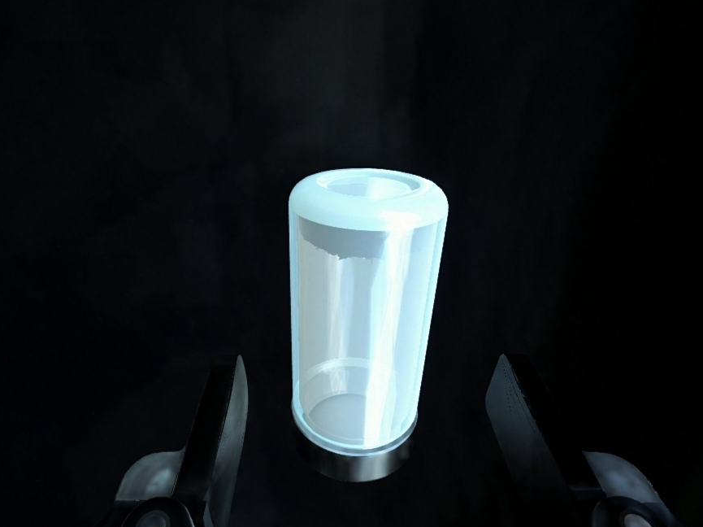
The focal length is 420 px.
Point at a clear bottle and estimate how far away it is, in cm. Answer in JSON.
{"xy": [366, 328], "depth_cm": 10.7}
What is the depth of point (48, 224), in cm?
13.8
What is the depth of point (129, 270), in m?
0.146
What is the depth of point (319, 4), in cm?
11.1
